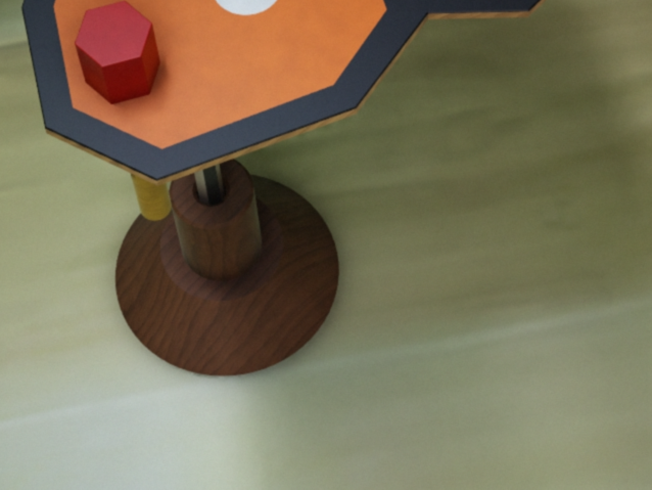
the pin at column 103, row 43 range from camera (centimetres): 40.9
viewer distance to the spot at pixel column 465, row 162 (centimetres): 65.8
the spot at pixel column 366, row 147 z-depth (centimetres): 66.1
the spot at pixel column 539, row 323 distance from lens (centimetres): 63.0
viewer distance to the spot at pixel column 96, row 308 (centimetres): 63.8
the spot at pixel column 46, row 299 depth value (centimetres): 64.1
